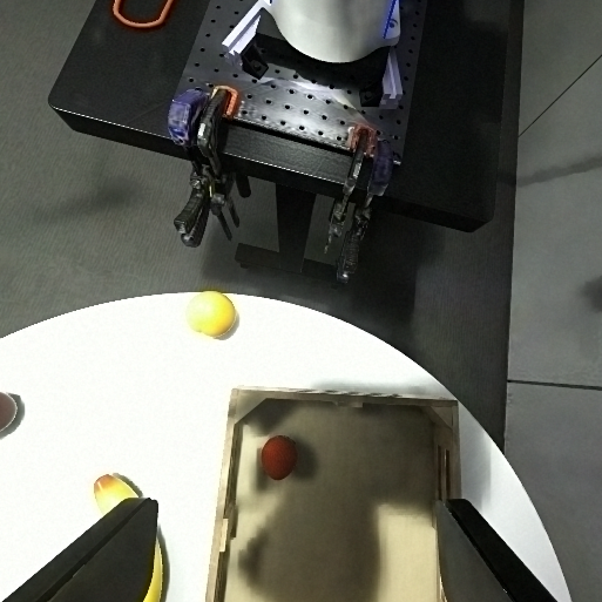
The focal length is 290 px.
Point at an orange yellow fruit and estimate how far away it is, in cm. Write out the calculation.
Position in the image: (221, 311)
Endpoints: (186, 305), (234, 321)
Size in the image = √((234 - 186)² + (321 - 305)²) = 51 px
Physical size ≈ 6.1 cm
Distance from the camera = focal length × physical size / size in the image = 290 × 6.1 / 51 = 34.7 cm
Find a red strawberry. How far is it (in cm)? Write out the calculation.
Position in the image: (283, 462)
Endpoints: (261, 457), (297, 457)
Size in the image = 297 - 261 = 36 px
Physical size ≈ 4.2 cm
Distance from the camera = focal length × physical size / size in the image = 290 × 4.2 / 36 = 33.8 cm
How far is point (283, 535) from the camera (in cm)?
35.3
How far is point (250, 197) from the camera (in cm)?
125.1
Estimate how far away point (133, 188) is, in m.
1.201
